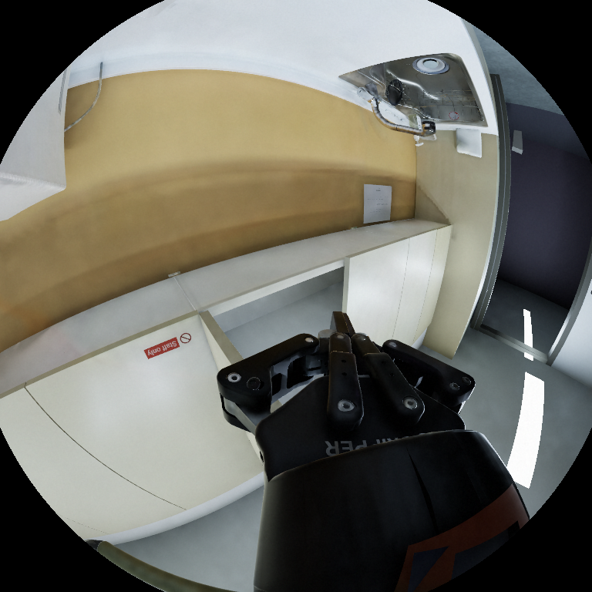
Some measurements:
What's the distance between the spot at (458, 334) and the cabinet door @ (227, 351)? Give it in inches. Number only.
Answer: 71.5
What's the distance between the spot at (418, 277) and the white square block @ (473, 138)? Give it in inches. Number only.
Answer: 39.9
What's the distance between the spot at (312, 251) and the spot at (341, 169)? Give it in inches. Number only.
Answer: 18.7
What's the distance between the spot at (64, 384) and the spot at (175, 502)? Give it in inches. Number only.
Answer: 25.9
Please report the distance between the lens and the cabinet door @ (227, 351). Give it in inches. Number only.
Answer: 11.1
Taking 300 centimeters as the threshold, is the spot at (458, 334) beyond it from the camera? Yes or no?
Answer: no
